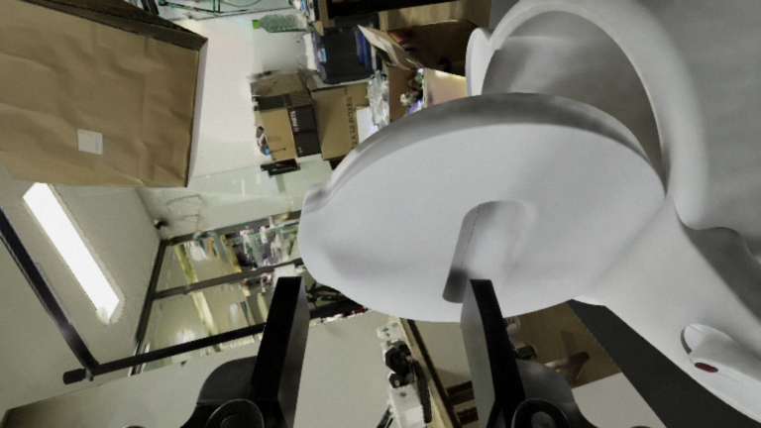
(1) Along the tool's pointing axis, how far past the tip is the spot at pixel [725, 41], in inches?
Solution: Roughly 1.0 in.
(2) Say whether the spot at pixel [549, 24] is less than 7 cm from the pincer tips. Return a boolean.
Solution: false
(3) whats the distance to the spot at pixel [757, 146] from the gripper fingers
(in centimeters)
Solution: About 10.8 cm from the spot at pixel [757, 146].
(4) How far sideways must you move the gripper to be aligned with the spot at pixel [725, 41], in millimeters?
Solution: About 88 mm right.
